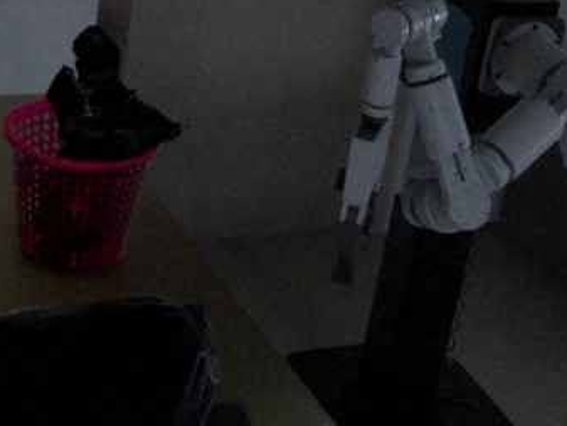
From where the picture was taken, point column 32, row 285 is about 2.79m away.
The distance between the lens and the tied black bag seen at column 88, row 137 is 2.70m.
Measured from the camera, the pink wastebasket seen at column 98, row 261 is 2.85m away.
